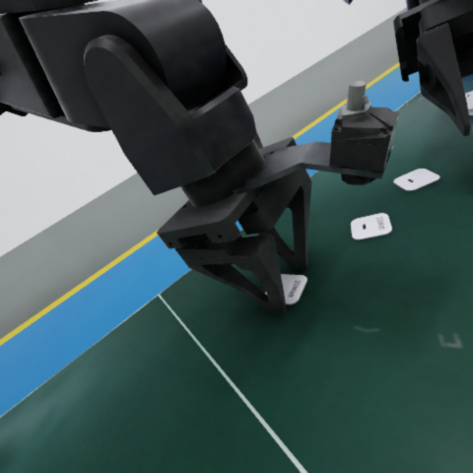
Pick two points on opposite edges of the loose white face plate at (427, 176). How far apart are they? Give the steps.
True size ≈ 3.1 cm
Opposite edges: (400, 186), (432, 172)
Size in pixels = √((432 - 400)² + (186 - 172)²) = 35 px
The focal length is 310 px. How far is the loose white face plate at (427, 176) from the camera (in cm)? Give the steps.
Depth = focal length × true size / size in pixels = 310 × 3.1 / 35 = 27.5 cm
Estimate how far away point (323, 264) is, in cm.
25.6
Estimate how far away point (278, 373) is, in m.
0.193
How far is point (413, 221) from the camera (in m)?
0.252
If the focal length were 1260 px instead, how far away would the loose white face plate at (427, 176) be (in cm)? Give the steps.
Depth = focal length × true size / size in pixels = 1260 × 3.1 / 35 = 111.6 cm
